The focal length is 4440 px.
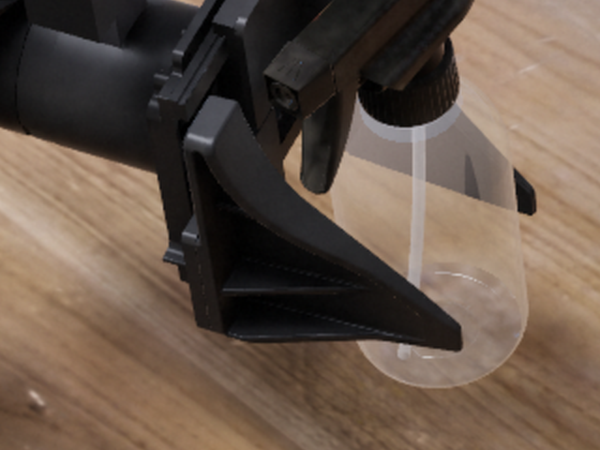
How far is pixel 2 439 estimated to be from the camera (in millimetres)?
1575

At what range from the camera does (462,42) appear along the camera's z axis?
166.2 cm

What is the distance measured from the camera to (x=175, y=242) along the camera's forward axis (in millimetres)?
1458

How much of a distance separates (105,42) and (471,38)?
0.846ft

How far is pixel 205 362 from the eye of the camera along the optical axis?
1.584 meters

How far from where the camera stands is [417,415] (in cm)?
155.9

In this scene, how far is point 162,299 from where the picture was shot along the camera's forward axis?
1.605 metres

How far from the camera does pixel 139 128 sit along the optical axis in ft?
4.714

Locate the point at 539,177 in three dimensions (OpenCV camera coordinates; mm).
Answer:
(87, -17, 1618)

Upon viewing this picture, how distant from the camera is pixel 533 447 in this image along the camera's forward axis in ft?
5.066

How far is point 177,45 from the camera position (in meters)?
1.404

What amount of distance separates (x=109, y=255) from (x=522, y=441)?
176mm

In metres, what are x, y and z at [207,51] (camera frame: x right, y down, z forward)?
(-0.029, -0.055, 1.410)

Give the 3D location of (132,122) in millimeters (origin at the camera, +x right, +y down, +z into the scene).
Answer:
(-54, -33, 1437)
